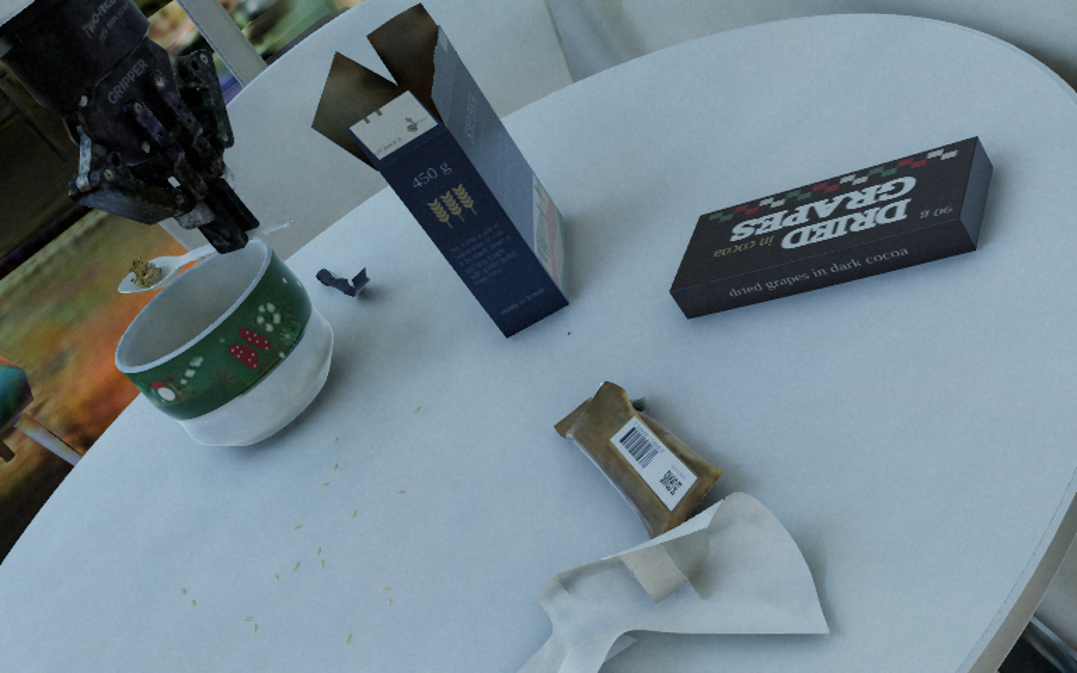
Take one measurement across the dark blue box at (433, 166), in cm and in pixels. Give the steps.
True size ≈ 17.8 cm
Edges: (372, 71), (534, 323)
Apparent size = √((534 − 372)² + (323 − 71)²) = 300 px
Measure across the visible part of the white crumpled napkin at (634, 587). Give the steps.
True size ≈ 11.0 cm
Edges: (541, 603), (803, 559)
Apparent size = √((803 − 541)² + (603 − 559)²) = 266 px
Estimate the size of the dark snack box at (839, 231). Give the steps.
True size ≈ 15.8 cm
Edges: (674, 279), (988, 189)
Apparent size = √((988 − 674)² + (279 − 189)²) = 327 px
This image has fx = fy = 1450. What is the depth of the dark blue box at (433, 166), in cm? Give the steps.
Distance = focal length × true size / apparent size = 1450 × 17.8 / 300 = 86.0 cm
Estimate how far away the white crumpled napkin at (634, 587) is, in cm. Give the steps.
Distance = focal length × true size / apparent size = 1450 × 11.0 / 266 = 60.0 cm
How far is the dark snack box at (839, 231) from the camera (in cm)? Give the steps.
Distance = focal length × true size / apparent size = 1450 × 15.8 / 327 = 70.1 cm
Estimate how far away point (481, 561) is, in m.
0.682
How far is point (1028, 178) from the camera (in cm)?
66.6
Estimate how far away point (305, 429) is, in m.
0.889
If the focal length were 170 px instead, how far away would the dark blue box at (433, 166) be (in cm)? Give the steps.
Distance = focal length × true size / apparent size = 170 × 17.8 / 300 = 10.1 cm
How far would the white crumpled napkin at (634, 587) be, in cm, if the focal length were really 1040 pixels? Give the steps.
Distance = focal length × true size / apparent size = 1040 × 11.0 / 266 = 43.0 cm
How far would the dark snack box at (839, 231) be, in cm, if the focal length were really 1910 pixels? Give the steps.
Distance = focal length × true size / apparent size = 1910 × 15.8 / 327 = 92.3 cm
